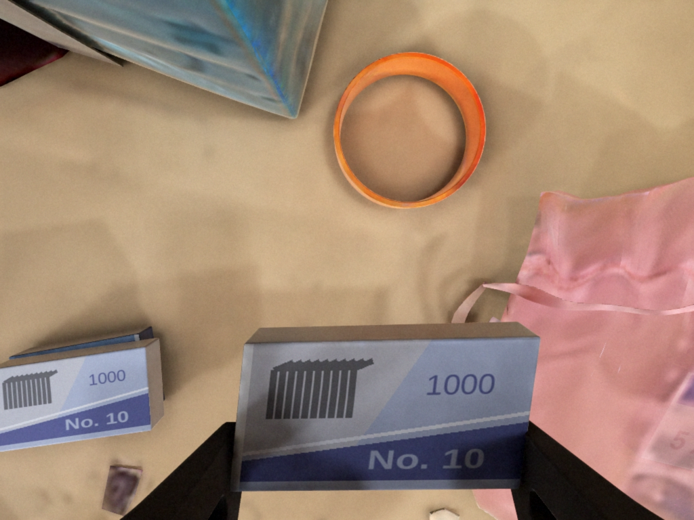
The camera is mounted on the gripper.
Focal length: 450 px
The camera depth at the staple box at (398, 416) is 9 centimetres.
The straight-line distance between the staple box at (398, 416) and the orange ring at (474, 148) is 11 centimetres.
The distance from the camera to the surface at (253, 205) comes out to 19 centimetres.
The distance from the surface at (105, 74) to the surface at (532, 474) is 20 centimetres.
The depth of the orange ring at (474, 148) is 17 centimetres.
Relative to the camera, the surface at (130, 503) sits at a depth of 20 centimetres.
